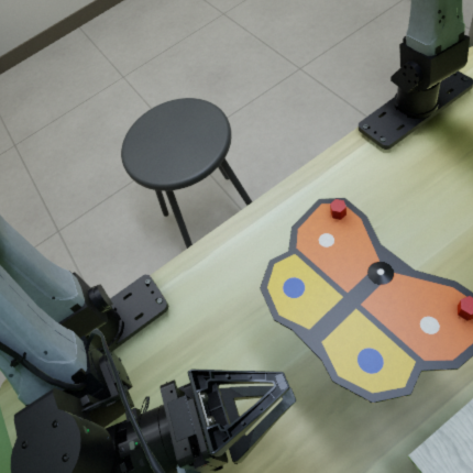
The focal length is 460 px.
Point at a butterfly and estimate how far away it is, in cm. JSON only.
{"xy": [332, 305], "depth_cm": 44.4}
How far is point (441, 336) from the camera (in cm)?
40.6
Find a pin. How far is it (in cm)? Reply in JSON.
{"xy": [469, 309], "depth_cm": 39.7}
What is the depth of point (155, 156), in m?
1.259
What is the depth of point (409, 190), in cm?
70.8
